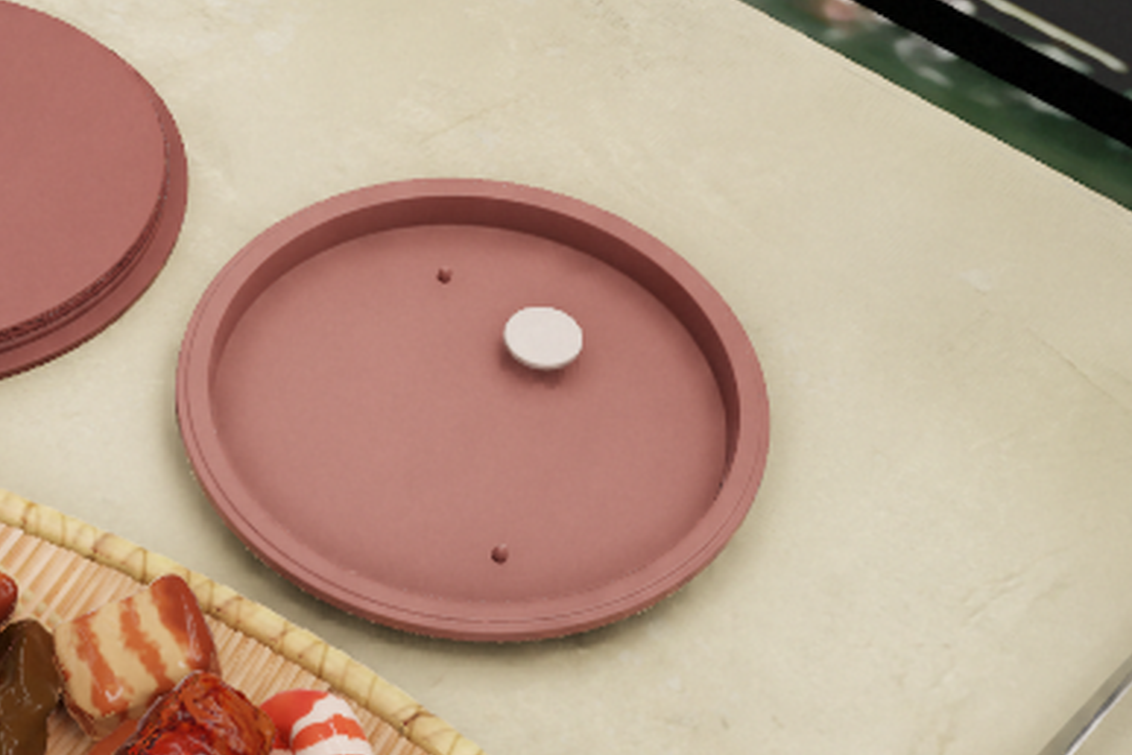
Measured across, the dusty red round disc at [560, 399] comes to 143 mm.
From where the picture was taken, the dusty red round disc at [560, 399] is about 549 mm away.
